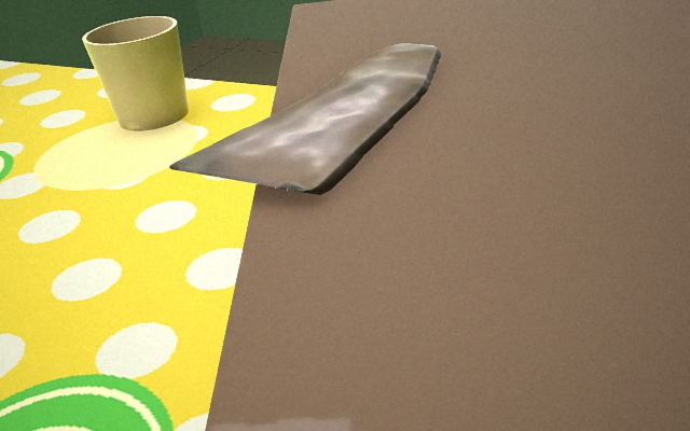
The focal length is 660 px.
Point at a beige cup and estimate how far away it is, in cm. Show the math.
Pixel: (135, 88)
Edge pixels: (100, 82), (183, 65)
Apparent size = sqrt((183 - 100)^2 + (82 - 65)^2) = 85 px
True size: about 4.4 cm
Depth = focal length * true size / apparent size = 660 * 4.4 / 85 = 34.2 cm
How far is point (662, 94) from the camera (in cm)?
16.2
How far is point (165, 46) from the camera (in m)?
0.346
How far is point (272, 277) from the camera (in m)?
0.115
